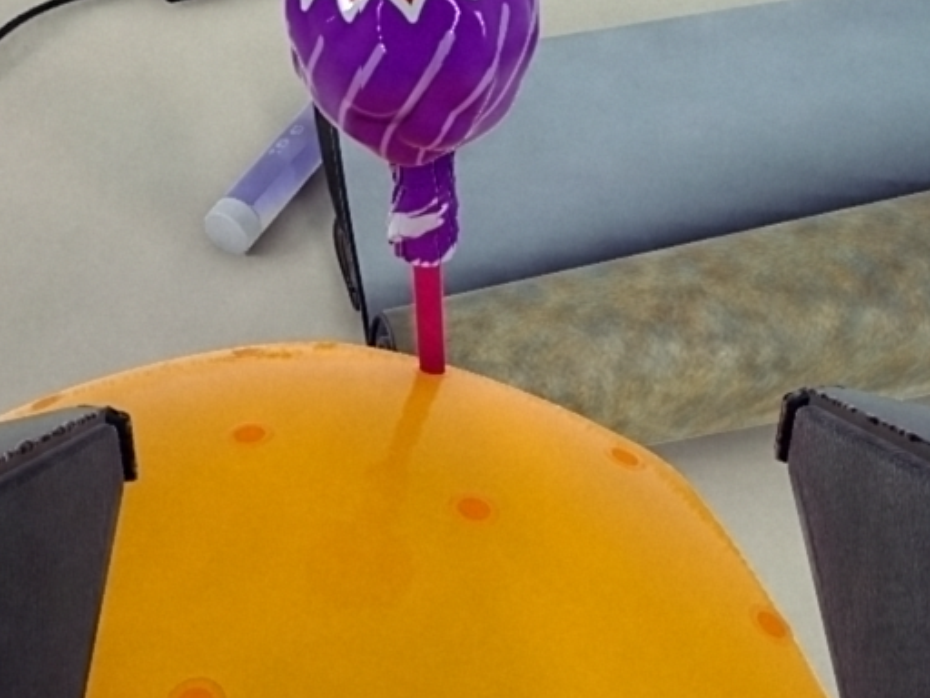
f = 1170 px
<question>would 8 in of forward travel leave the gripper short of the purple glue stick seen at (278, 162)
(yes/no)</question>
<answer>yes</answer>
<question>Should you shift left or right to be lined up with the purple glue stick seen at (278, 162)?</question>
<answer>Left, I think.</answer>
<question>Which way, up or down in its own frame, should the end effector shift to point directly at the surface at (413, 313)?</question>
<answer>For pointing at the surface at (413, 313), the required vertical shift in the end effector's frame is down.</answer>
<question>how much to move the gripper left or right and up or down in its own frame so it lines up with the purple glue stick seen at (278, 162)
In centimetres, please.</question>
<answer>The gripper should go 6.3 cm to the left and 12.3 cm down.</answer>
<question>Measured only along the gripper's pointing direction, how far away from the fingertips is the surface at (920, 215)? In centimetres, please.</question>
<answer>30.4 cm or so.</answer>
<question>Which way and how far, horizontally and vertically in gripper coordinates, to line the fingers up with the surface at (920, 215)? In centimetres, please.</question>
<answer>In gripper coordinates, pointing the fingers straight at the surface at (920, 215) calls for a shift of 16.4 cm to the right and 10.6 cm down.</answer>
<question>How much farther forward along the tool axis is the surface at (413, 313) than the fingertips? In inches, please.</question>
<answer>10.8 in ahead.</answer>
